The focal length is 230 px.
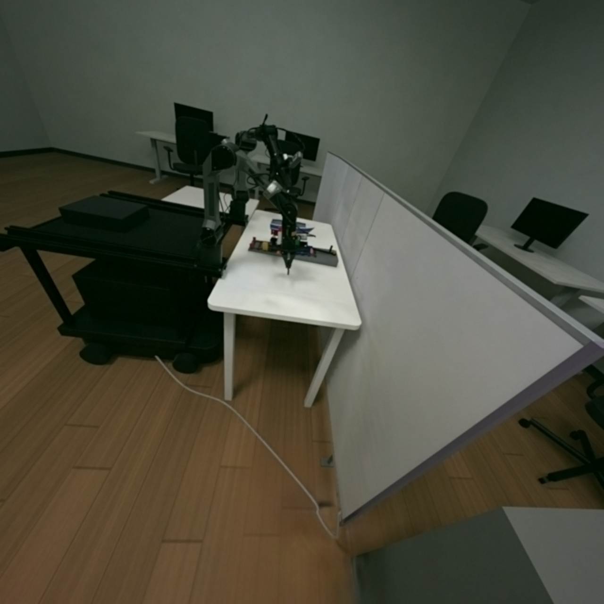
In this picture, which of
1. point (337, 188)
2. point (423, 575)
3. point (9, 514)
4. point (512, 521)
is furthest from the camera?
point (337, 188)

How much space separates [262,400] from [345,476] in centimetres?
61.0

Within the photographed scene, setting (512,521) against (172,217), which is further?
(172,217)

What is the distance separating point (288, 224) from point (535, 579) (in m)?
0.953

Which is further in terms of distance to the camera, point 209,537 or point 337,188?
point 337,188

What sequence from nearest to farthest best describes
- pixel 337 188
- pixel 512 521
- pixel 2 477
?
pixel 512 521
pixel 2 477
pixel 337 188

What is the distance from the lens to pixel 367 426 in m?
0.806

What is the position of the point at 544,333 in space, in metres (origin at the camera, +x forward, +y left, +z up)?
(0.334, -0.354, -0.046)

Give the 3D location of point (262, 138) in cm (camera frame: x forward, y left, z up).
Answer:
(99.7, 17.4, 71.4)

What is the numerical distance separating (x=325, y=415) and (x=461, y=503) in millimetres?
771

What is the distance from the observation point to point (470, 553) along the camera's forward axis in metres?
0.460

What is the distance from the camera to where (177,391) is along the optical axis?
1.304 metres

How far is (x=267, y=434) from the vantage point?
122.1 centimetres

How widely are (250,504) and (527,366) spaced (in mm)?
1155

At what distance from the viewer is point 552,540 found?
39.2 cm

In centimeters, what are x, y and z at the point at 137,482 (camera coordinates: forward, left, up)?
(97.4, 70.0, -76.8)

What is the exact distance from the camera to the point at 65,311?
117.4cm

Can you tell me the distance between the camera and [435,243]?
596 millimetres

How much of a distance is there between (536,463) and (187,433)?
2.045m

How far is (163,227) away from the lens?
3.949 ft

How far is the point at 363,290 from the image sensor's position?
1.027m

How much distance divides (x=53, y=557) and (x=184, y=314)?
98.0cm
